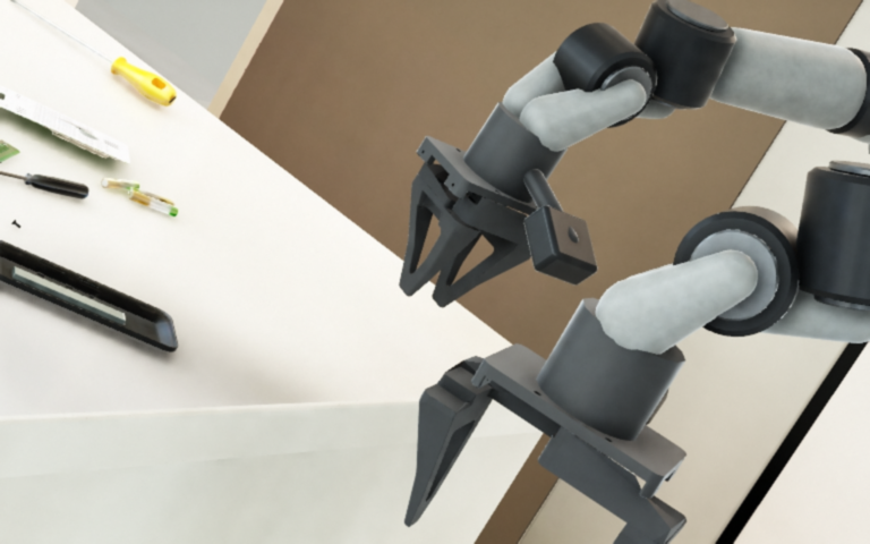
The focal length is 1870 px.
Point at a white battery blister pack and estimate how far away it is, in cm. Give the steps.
Position in the image: (32, 108)
Endpoints: (4, 98), (129, 153)
Apparent size = √((129 − 4)² + (153 − 98)²) = 137 px
Real size ≈ 10.8 cm
Depth = focal length × real size / apparent size = 1870 × 10.8 / 137 = 147.4 cm
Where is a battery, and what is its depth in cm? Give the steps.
Position in the image: (136, 198)
Endpoints: (129, 194), (177, 213)
Apparent size = √((177 − 129)² + (213 − 194)²) = 52 px
Real size ≈ 4.2 cm
Depth = focal length × real size / apparent size = 1870 × 4.2 / 52 = 151.0 cm
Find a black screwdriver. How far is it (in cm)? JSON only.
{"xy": [59, 189], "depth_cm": 136.5}
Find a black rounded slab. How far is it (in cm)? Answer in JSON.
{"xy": [13, 262], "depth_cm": 119.7}
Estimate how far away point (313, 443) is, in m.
1.295
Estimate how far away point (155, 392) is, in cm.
113.6
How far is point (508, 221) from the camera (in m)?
1.273
